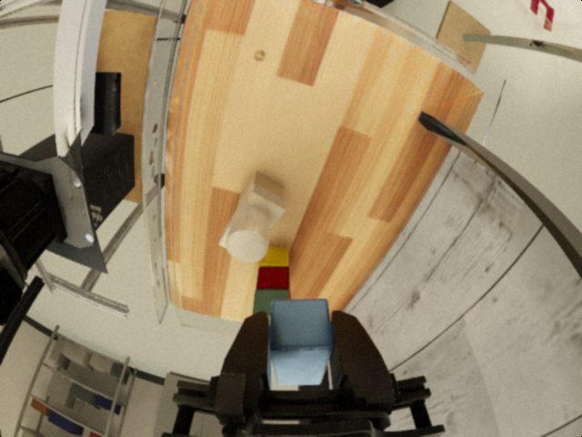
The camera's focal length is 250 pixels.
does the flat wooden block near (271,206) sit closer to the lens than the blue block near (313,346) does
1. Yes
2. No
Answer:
2
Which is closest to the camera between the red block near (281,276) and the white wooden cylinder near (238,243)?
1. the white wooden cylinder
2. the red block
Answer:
1
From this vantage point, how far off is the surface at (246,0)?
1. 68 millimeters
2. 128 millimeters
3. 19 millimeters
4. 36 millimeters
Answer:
2
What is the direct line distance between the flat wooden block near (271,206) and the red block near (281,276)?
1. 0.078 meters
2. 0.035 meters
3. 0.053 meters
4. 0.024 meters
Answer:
1
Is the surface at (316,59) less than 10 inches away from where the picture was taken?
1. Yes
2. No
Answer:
1
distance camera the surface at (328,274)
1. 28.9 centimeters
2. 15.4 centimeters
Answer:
1
